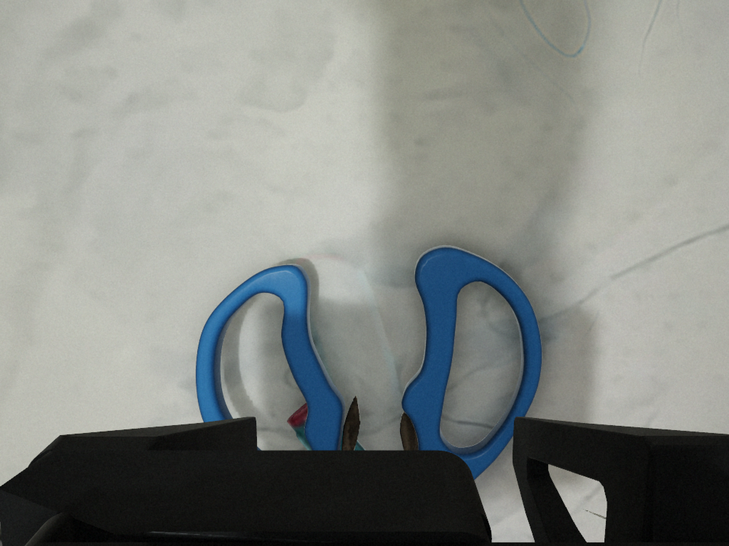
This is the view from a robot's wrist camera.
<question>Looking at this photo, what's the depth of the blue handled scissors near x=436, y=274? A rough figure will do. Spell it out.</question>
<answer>Eight inches</answer>
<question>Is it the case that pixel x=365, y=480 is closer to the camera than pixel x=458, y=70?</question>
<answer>Yep</answer>
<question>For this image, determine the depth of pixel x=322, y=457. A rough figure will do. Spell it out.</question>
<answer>Four inches</answer>
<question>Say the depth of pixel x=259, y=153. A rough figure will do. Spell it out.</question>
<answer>Nine inches</answer>
